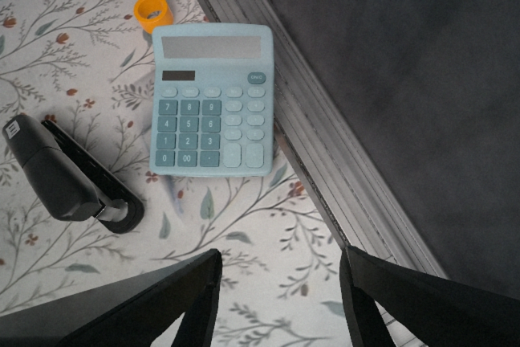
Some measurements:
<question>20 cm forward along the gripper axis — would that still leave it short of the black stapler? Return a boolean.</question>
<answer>false</answer>
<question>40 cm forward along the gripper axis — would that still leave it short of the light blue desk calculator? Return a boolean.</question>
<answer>false</answer>
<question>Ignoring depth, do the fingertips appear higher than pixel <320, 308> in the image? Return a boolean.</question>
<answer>true</answer>
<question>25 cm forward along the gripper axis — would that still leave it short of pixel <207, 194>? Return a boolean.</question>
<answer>false</answer>
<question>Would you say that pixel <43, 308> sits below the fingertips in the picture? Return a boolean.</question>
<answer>true</answer>
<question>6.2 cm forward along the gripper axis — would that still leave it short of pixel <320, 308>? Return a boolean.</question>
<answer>true</answer>
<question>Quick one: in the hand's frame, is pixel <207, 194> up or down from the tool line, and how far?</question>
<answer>down 2.1 cm</answer>
